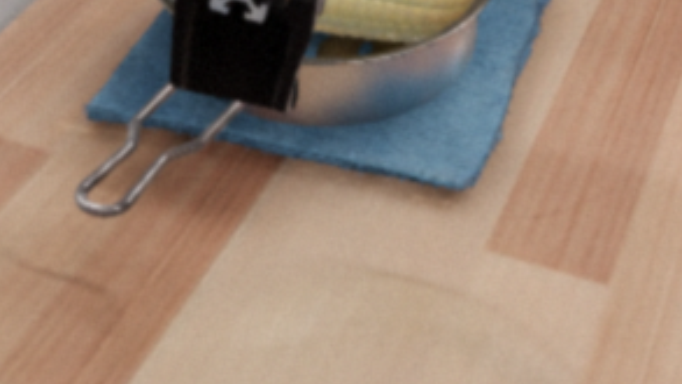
Estimate the camera's range to the blue napkin located at [464, 140]. Use centimeters. Leave out the unit. -> 32.1
what depth is pixel [105, 105] at
Use centimeters. Leave out the unit. -> 33.1
Work out how far pixel [24, 122] is from the camera's viewpoint. Use centimeters. Leave out the unit. -> 33.5
Any idea how far pixel [606, 210] is from the blue napkin located at [464, 140]? Use centimeters. Leave out the unit. -> 4.1
